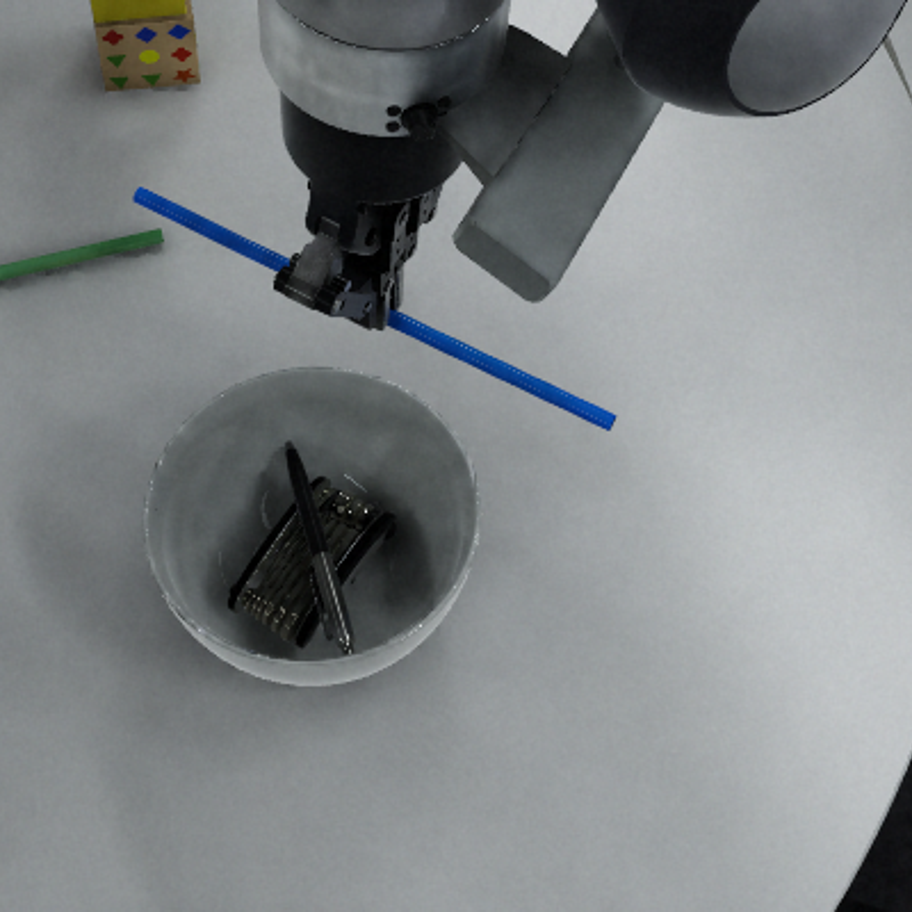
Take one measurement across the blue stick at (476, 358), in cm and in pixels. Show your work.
True span ≈ 11.3 cm
Edge pixels: (390, 317), (612, 423)
Span in pixels = √((612 - 390)² + (423 - 317)²) = 246 px
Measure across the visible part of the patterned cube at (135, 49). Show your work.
True span ≈ 5.3 cm
Edge pixels: (100, 55), (195, 41)
Span in pixels = √((195 - 100)² + (55 - 41)²) = 96 px
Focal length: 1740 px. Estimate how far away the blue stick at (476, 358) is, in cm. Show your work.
Depth = focal length × true span / span in pixels = 1740 × 11.3 / 246 = 79.9 cm
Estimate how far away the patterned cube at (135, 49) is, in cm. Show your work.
Depth = focal length × true span / span in pixels = 1740 × 5.3 / 96 = 96.1 cm
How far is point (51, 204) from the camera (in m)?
0.956
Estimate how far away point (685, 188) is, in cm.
100.8
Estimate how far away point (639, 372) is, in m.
0.944
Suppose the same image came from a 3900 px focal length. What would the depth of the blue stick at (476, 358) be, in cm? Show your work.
Depth = focal length × true span / span in pixels = 3900 × 11.3 / 246 = 179.1 cm
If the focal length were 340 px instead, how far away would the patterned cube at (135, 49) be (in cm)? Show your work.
Depth = focal length × true span / span in pixels = 340 × 5.3 / 96 = 18.8 cm
